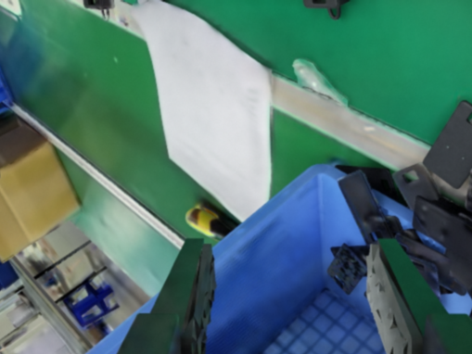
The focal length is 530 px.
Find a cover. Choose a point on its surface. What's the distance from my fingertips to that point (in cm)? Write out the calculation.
Where the fingertips would meet: pixel (290, 269), depth ≈ 13.2 cm
Cover: pixel (343, 263), depth ≈ 53.7 cm
Forward = object depth − fingertip depth = 53.7 − 13.2 = 40.5 cm
Right of the fingertips ≈ 7.5 cm
Down from the fingertips ≈ 5.8 cm
Straight-line distance = √(forward² + right² + down²) = √(40.5² + 7.5² + 5.8²) = 41.6 cm
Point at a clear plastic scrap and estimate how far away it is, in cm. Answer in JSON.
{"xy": [300, 66], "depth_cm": 47.3}
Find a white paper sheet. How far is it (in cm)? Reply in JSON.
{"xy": [211, 83], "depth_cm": 59.4}
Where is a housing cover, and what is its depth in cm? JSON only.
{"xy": [447, 227], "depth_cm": 40.0}
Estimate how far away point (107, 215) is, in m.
1.25
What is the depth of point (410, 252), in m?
0.45
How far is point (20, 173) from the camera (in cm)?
124.6
